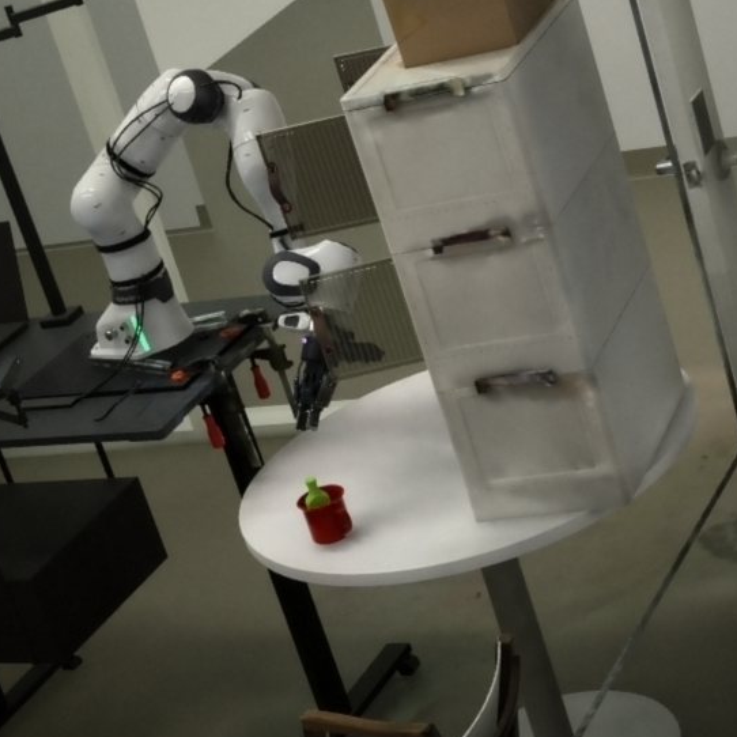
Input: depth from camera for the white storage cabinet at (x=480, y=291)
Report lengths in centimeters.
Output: Depth: 402 cm.
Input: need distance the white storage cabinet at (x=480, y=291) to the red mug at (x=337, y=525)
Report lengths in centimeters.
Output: 57 cm
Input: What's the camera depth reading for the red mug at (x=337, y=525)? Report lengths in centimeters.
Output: I'd say 431 cm.
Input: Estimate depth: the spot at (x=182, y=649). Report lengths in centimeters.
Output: Around 576 cm.
